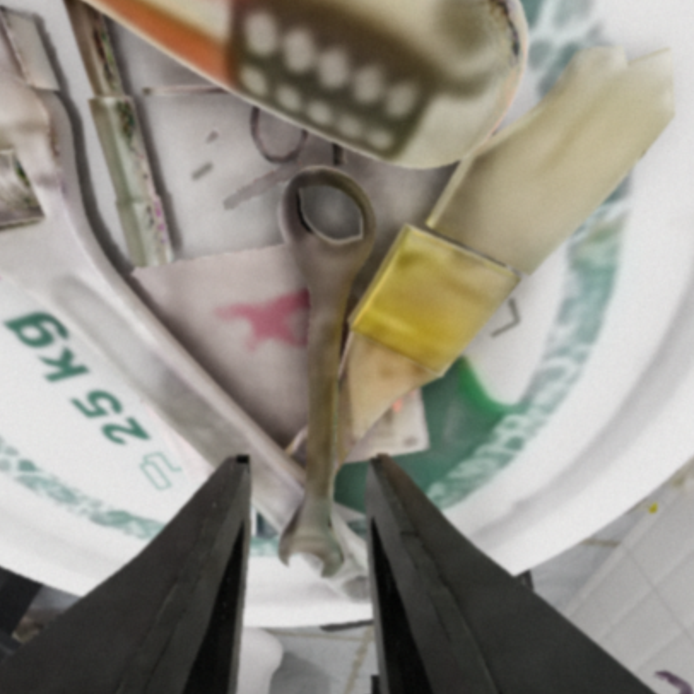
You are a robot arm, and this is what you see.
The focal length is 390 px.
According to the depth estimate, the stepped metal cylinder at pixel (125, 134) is 8.9 centimeters from the camera.
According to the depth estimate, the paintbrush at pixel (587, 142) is 9.7 centimeters from the camera.
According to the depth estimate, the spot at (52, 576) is 15.2 centimeters from the camera.
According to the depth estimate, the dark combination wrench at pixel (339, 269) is 10.9 centimeters from the camera.
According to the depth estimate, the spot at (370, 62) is 6.6 centimeters from the camera.
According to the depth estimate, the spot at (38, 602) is 72.0 centimeters from the camera.
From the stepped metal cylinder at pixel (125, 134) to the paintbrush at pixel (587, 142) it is 10.2 centimeters.
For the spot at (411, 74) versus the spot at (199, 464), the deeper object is the spot at (199, 464).
